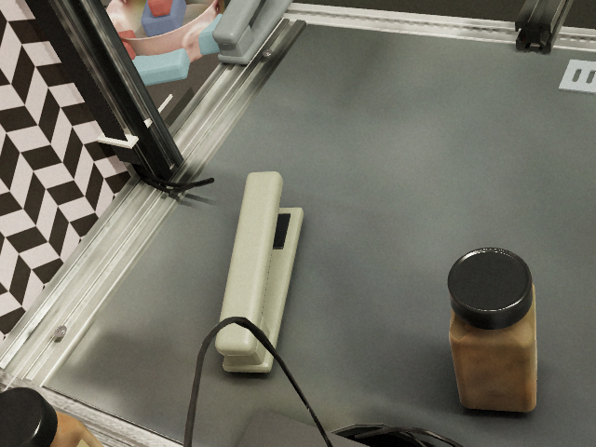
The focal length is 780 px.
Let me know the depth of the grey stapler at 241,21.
~74 centimeters

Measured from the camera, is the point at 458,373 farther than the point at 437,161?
no

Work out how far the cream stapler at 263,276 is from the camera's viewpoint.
~52 centimeters

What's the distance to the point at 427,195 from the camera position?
~60 centimeters

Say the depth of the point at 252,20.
~77 centimeters

